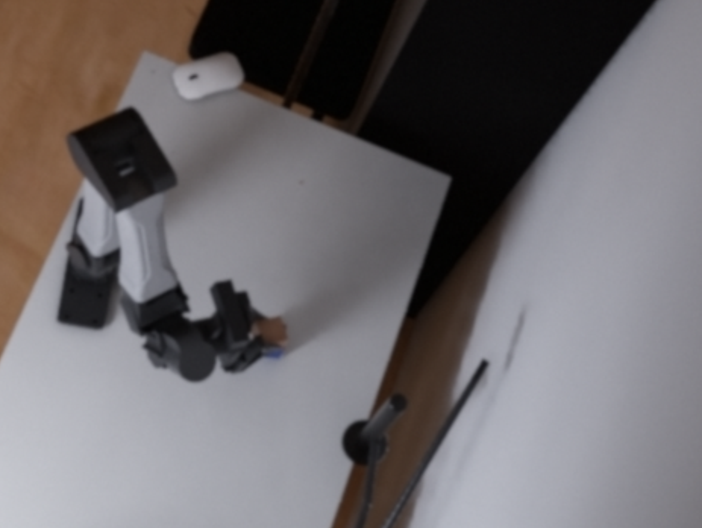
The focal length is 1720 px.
In this photo, of point (522,431) and the white computer mouse at (193,81), the more distant one is the white computer mouse at (193,81).
The distance between the lens and point (458,173) is 9ft.
The distance between the lens and point (628,410) is 5ft.
The camera sees point (505,428) at a depth of 7ft.
The depth at point (535,480) is 6ft.
Point (428,483) lies at roughly 8ft from the camera.
